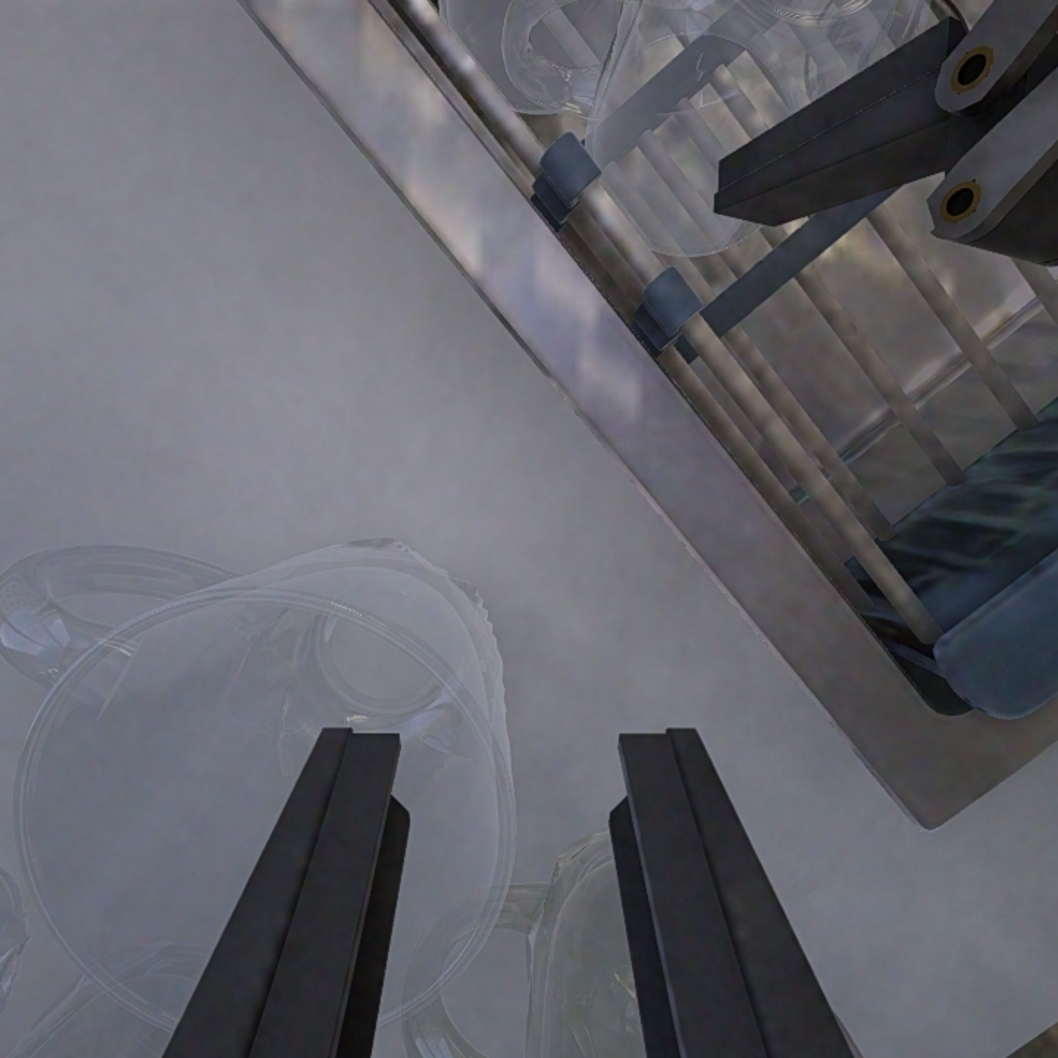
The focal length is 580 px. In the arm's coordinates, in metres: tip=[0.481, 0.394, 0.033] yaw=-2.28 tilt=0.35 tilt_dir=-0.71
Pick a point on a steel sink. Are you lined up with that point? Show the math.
Steel sink: pixel (676, 462)
Where the gripper would land: (509, 742)
Gap right in the picture ≈ 0.048 m
Gap up in the picture ≈ 0.052 m
Picture right, in the arm's axes = (cos(yaw), sin(yaw)) = (cos(-2.28), sin(-2.28)) = (-0.651, -0.759)
Picture up, in the arm's axes = (-sin(yaw), cos(yaw)) = (0.759, -0.651)
Move = gap right * picture right + gap up * picture up = 0.048 * (-0.651, -0.759) + 0.052 * (0.759, -0.651) = (0.008, -0.070) m
New position = tip + move = (0.481, 0.394) + (0.008, -0.070) = (0.489, 0.324) m
Length of the move = sqrt(0.008^2 + (-0.070)^2) = 0.070 m
Lined up (within 0.02 m)? 0.070 >= 0.02, so no
